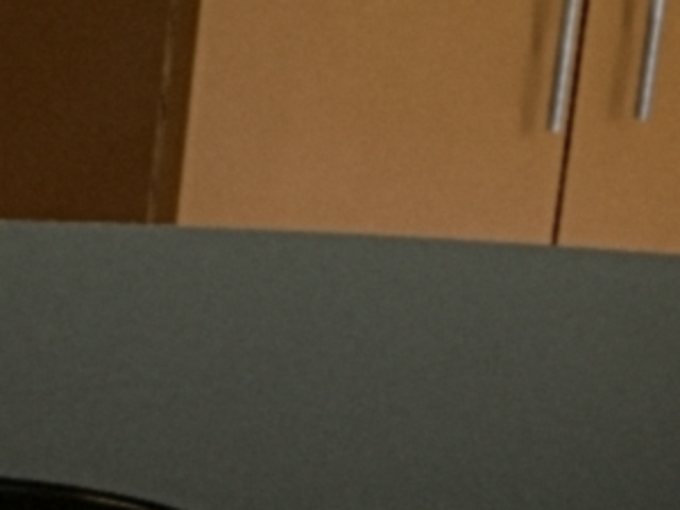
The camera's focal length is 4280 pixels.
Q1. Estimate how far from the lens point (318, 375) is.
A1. Roughly 66.7 cm from the viewpoint.

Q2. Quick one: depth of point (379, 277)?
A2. It's about 73.6 cm away.

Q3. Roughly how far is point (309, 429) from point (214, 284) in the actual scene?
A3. I'd say 8.5 cm.

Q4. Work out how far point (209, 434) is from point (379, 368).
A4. About 5.5 cm, straight-line.

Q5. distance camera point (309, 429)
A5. About 63.6 cm from the camera.

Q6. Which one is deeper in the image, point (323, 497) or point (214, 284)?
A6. Point (214, 284), it's more distant.

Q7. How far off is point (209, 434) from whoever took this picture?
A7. 62.7 cm or so.

